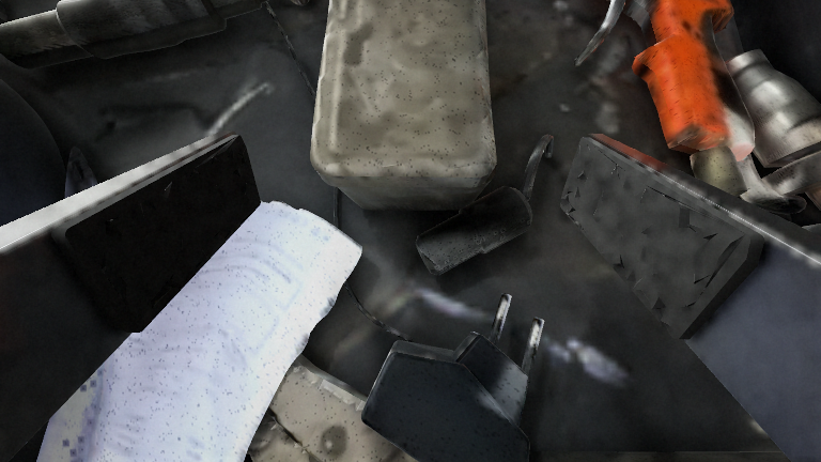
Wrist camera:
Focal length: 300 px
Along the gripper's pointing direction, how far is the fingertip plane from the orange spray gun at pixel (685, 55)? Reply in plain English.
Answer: About 10.2 cm along the axis.
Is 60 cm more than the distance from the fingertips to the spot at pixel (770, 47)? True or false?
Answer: true
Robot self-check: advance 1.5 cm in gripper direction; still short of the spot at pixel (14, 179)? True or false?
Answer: true
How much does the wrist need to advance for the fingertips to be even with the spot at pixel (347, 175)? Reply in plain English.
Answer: 1.8 cm forward.
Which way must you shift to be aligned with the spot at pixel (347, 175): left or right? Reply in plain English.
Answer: That's left.
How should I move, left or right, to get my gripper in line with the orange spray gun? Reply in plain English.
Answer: Right, as far as I can tell.
